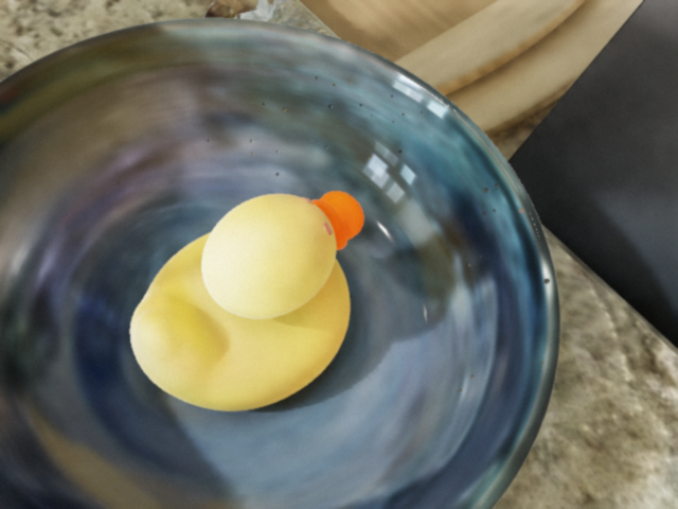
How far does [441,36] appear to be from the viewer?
436mm

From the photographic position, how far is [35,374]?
0.641ft

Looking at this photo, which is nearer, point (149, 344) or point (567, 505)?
point (149, 344)

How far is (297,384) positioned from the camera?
19.1cm

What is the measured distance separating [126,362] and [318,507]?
3.19 inches

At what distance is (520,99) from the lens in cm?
43.7

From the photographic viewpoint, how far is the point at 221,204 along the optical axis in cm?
24.1

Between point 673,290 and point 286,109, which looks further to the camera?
point 673,290

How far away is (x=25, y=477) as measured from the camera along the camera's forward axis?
167mm

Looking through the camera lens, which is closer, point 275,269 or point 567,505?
point 275,269

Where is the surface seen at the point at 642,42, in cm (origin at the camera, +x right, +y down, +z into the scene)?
(13.7, -9.6, 27.1)

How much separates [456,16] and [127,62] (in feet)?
1.012

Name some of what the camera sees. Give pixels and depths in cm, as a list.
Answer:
- yellow rubber duck [257, 332]: 18.6 cm

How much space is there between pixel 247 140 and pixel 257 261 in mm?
100

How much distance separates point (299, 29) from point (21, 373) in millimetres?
149

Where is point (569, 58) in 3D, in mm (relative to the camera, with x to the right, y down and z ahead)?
(179, -152, 464)

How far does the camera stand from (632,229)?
28.7 cm

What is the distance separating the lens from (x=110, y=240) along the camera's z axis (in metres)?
0.227
